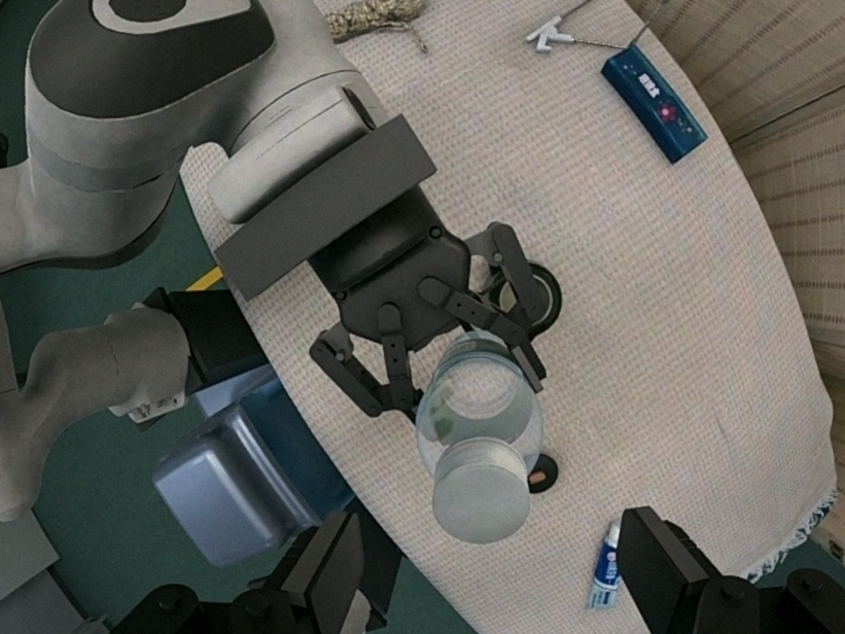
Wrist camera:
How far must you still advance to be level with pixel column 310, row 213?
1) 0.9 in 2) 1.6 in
2)

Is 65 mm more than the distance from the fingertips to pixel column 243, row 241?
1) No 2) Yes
1)

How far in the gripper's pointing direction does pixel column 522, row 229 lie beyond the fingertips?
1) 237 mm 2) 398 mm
2)

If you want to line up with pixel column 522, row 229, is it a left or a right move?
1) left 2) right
2)

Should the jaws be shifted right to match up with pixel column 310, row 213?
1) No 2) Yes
1)

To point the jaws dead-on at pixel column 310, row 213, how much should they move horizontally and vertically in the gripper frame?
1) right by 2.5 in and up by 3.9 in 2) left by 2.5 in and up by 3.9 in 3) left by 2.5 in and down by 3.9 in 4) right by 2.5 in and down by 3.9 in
2)

